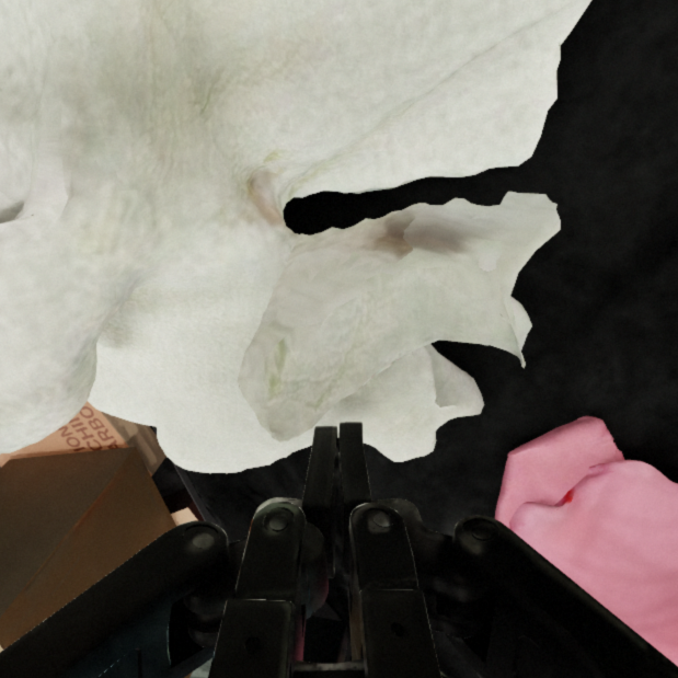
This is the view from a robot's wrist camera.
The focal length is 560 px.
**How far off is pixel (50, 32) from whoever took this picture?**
0.121 meters

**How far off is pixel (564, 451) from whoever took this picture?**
0.225 meters

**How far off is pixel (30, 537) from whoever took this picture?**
0.692 meters

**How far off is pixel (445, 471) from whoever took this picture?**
0.253 meters

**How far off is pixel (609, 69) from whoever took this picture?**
0.153 meters

